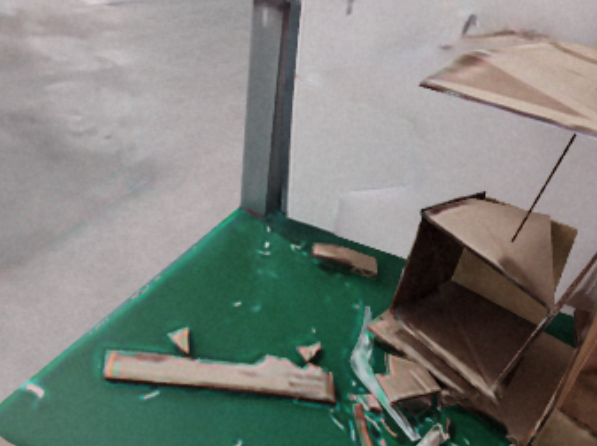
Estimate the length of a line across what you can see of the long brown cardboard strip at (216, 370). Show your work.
Actual size ≈ 18.8 cm
Edges: (104, 358), (332, 383)
Size in pixels = √((332 − 104)² + (383 − 358)²) = 229 px
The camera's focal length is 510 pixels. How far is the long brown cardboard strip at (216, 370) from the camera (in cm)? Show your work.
Distance = focal length × actual size / size in pixels = 510 × 18.8 / 229 = 41.9 cm
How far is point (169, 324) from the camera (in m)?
0.471
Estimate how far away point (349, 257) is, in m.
0.577
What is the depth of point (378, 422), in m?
0.408
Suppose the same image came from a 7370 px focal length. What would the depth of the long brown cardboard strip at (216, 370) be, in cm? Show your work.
Distance = focal length × actual size / size in pixels = 7370 × 18.8 / 229 = 605.0 cm
